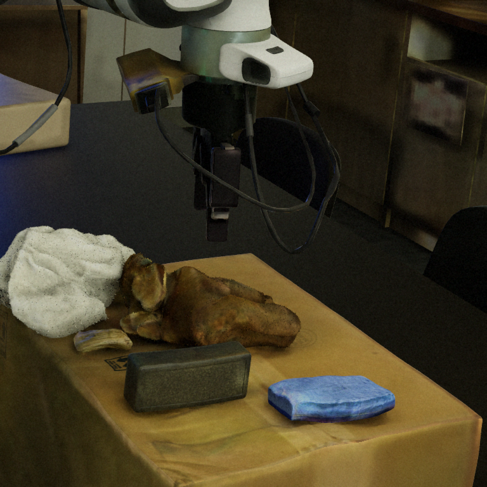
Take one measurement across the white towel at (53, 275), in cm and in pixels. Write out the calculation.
Actual span ≈ 13.5 cm
Edge pixels: (4, 255), (113, 300)
Apparent span = √((113 - 4)² + (300 - 255)²) = 118 px
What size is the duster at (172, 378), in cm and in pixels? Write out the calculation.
Actual span ≈ 12.6 cm
Edge pixels: (124, 384), (249, 369)
Apparent span = √((249 - 124)² + (384 - 369)²) = 126 px
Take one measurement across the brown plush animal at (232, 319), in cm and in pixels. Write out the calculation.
Actual span ≈ 20.3 cm
Edge pixels: (120, 289), (295, 337)
Apparent span = √((295 - 120)² + (337 - 289)²) = 181 px
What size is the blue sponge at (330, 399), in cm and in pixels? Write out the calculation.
Actual span ≈ 12.4 cm
Edge pixels: (268, 399), (395, 399)
Apparent span = 395 - 268 = 127 px
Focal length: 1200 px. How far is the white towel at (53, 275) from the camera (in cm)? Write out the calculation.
Distance = focal length · actual span / apparent span = 1200 · 13.5 / 118 = 137.3 cm
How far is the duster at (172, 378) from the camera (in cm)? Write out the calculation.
Distance = focal length · actual span / apparent span = 1200 · 12.6 / 126 = 120.0 cm
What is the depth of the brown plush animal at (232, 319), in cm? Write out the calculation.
Distance = focal length · actual span / apparent span = 1200 · 20.3 / 181 = 134.6 cm
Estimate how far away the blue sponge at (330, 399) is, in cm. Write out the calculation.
Distance = focal length · actual span / apparent span = 1200 · 12.4 / 127 = 117.2 cm
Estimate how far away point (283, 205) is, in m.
2.553
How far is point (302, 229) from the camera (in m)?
2.426
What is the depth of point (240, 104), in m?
1.185
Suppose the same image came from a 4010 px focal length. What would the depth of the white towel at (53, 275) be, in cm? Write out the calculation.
Distance = focal length · actual span / apparent span = 4010 · 13.5 / 118 = 458.8 cm
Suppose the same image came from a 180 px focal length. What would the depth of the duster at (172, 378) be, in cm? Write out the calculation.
Distance = focal length · actual span / apparent span = 180 · 12.6 / 126 = 18.0 cm
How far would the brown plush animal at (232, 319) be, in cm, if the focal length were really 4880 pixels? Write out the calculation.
Distance = focal length · actual span / apparent span = 4880 · 20.3 / 181 = 547.3 cm
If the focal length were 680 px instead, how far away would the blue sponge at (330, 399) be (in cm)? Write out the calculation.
Distance = focal length · actual span / apparent span = 680 · 12.4 / 127 = 66.4 cm
